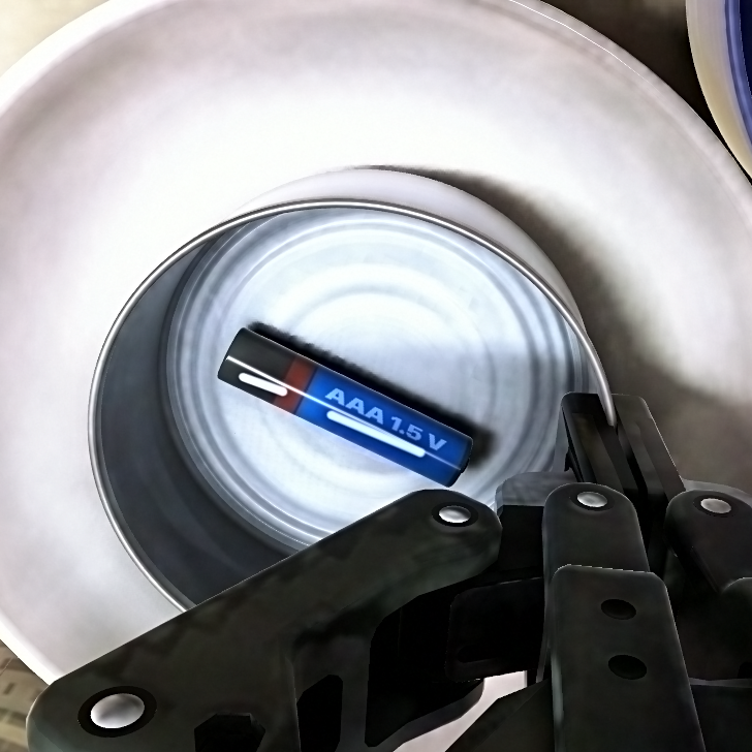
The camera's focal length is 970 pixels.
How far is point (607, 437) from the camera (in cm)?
14.8
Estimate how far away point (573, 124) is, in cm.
15.4
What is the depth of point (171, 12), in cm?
13.0
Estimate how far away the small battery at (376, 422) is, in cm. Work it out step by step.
Actual span ≈ 4.8 cm
Opposite edges: (227, 351), (467, 465)
Apparent span = √((467 - 227)² + (465 - 351)²) = 266 px
Distance from the camera = focal length × actual span / apparent span = 970 × 4.8 / 266 = 17.5 cm
